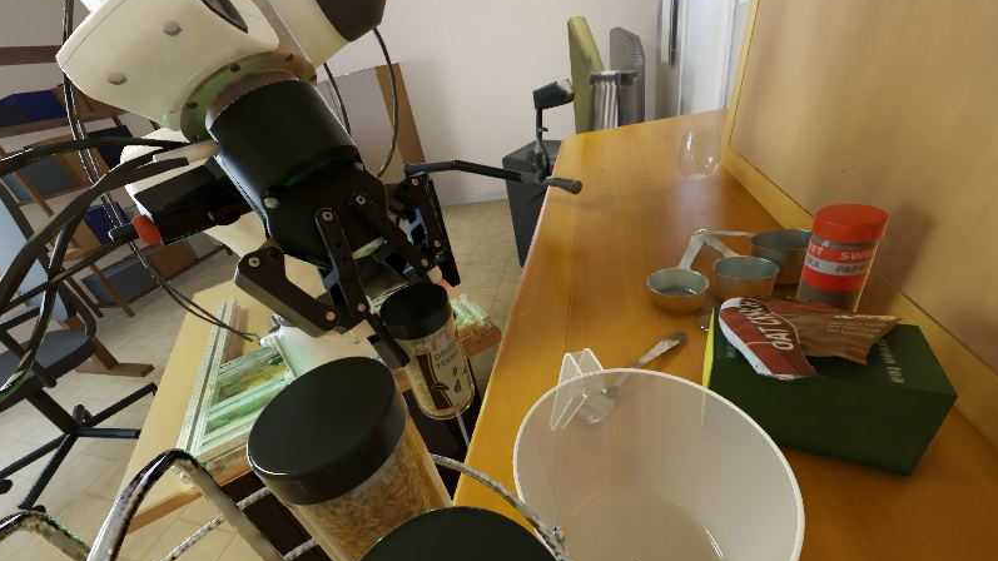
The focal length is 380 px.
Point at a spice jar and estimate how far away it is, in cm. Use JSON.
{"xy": [441, 370], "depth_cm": 24.1}
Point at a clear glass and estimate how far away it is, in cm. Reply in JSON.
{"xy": [698, 148], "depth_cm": 74.5}
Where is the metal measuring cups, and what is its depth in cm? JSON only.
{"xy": [668, 286], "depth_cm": 50.1}
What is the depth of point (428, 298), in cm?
23.7
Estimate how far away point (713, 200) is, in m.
0.692
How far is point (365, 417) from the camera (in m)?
0.103
